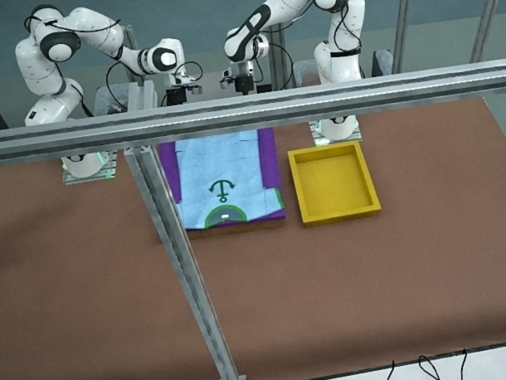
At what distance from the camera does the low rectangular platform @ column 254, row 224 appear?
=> Around 6.7 feet.
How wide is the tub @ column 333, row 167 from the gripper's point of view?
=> Around 0.9 feet.
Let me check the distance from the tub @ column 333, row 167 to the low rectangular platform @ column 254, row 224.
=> Around 1.4 feet.
